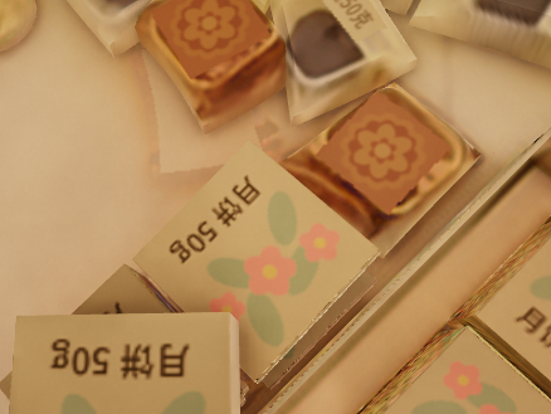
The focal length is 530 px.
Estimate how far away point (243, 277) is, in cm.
25.7
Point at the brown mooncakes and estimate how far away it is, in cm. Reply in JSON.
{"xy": [217, 73], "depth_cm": 36.3}
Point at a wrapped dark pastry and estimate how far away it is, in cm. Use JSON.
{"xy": [356, 52], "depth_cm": 35.3}
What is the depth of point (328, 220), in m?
0.258
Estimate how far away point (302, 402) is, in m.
0.311
